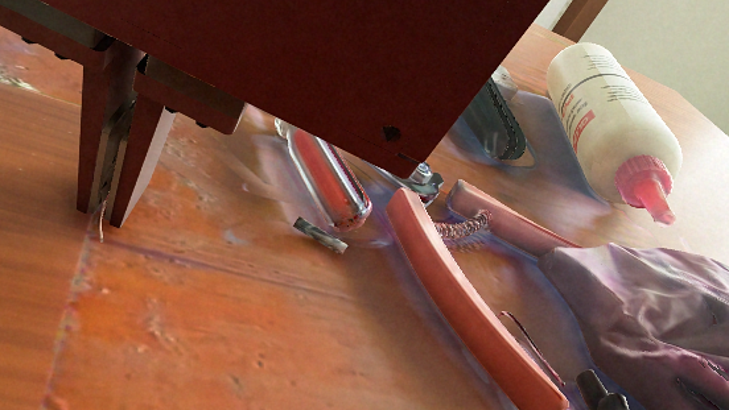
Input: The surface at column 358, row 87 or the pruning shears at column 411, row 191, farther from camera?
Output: pruning shears at column 411, row 191
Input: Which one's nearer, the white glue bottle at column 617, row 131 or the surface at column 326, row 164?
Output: surface at column 326, row 164
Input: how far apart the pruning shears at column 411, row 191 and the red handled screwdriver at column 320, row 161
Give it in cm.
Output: 4.5
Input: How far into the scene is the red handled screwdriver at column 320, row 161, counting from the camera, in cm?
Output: 25.4
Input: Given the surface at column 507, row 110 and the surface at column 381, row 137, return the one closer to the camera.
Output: surface at column 381, row 137
